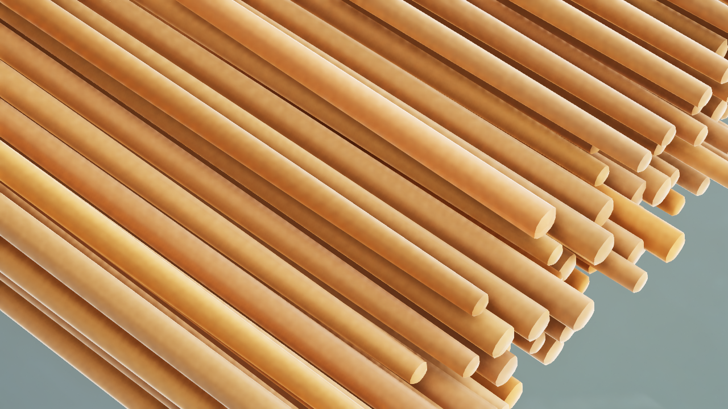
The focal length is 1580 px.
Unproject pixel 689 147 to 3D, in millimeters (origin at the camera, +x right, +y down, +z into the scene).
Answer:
(72, -13, 350)

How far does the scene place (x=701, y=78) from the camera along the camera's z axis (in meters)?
0.355

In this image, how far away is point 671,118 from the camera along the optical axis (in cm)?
34.6

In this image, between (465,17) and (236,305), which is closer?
(236,305)

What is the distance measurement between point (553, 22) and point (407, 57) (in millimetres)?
34

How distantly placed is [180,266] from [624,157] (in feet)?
0.310

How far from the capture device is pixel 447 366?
30.6 centimetres

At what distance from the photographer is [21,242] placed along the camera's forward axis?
30.8cm

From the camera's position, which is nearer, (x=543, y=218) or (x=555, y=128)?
(x=543, y=218)

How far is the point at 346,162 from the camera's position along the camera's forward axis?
13.10 inches

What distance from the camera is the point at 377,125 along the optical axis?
333mm

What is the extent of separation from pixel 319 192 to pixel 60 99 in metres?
0.066

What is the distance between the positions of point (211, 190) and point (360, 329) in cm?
4.6

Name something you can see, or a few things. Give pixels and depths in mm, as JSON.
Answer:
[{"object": "chopstick", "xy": [137, 79], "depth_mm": 336}]

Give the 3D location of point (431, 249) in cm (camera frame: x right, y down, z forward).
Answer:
(1.4, 0.9, 31.9)

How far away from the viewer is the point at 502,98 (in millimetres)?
350

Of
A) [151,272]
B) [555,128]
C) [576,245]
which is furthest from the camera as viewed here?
[555,128]

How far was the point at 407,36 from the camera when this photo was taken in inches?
14.14
